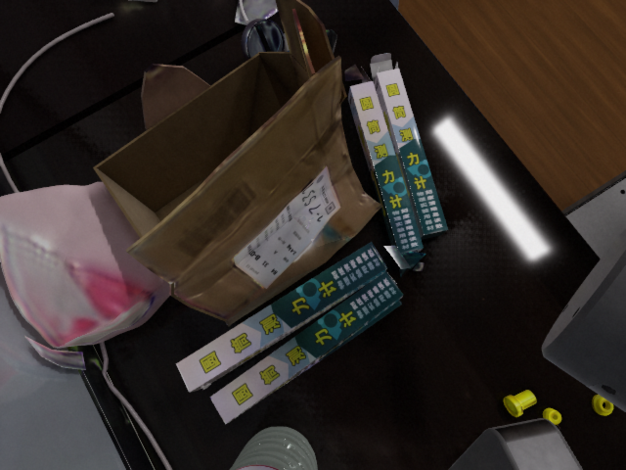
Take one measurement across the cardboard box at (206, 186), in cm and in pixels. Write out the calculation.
Actual size ≈ 21.9 cm
Edge pixels: (132, 225), (341, 117)
Size in pixels = √((341 − 132)² + (225 − 117)²) = 235 px
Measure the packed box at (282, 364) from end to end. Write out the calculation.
Actual size ≈ 22.1 cm
Edge pixels: (218, 411), (395, 284)
Size in pixels = √((395 − 218)² + (411 − 284)²) = 218 px
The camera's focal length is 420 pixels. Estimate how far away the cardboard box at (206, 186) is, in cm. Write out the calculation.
Distance from the camera = focal length × actual size ÷ size in pixels = 420 × 21.9 ÷ 235 = 39.1 cm
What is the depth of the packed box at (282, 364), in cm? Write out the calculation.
Distance from the camera = focal length × actual size ÷ size in pixels = 420 × 22.1 ÷ 218 = 42.6 cm
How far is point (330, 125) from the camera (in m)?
0.39
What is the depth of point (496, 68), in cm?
139.5
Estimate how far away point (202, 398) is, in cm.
48.0
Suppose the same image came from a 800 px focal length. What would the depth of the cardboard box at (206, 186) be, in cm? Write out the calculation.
Distance from the camera = focal length × actual size ÷ size in pixels = 800 × 21.9 ÷ 235 = 74.6 cm
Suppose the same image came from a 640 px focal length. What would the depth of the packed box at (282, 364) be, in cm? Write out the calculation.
Distance from the camera = focal length × actual size ÷ size in pixels = 640 × 22.1 ÷ 218 = 64.9 cm
